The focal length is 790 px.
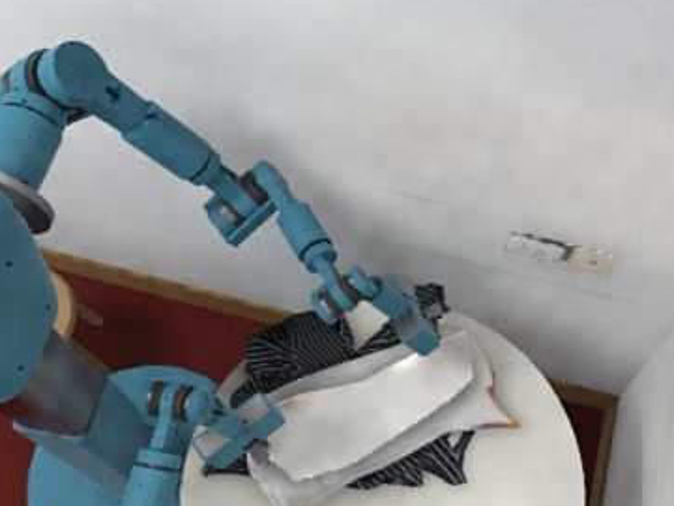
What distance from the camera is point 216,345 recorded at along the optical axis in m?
2.540

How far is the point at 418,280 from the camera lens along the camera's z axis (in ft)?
6.569

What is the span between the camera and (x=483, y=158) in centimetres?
147.8

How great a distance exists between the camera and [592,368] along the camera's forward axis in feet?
7.022

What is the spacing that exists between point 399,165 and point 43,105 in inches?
25.26

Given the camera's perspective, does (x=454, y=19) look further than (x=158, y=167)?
No

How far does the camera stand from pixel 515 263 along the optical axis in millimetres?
1775

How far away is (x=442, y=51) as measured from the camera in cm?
127.4

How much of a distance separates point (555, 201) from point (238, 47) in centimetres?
65.4

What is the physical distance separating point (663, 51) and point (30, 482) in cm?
179.4

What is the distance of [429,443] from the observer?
1.588 metres

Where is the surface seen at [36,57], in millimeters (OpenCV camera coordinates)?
(-455, -300, 1318)

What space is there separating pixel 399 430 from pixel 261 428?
303 millimetres

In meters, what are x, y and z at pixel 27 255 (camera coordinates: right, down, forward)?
(-0.431, 0.007, 1.196)

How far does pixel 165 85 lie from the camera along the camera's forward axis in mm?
1615
